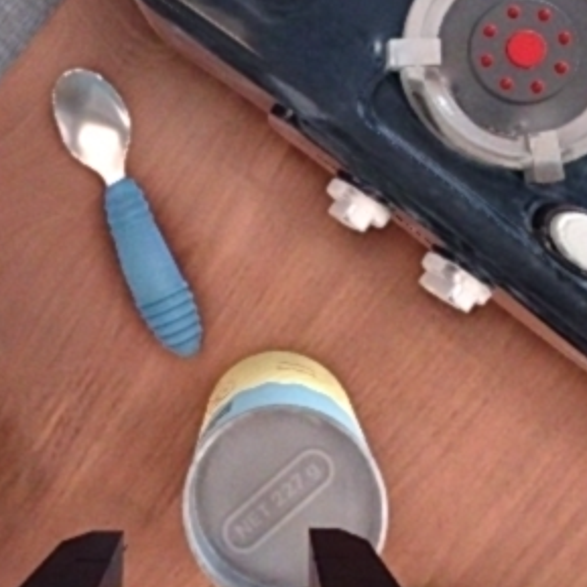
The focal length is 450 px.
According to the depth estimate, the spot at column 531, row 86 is 153 millimeters from the camera.
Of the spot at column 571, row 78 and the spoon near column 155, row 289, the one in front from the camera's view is the spot at column 571, row 78.
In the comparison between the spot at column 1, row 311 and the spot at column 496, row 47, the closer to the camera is the spot at column 496, row 47.
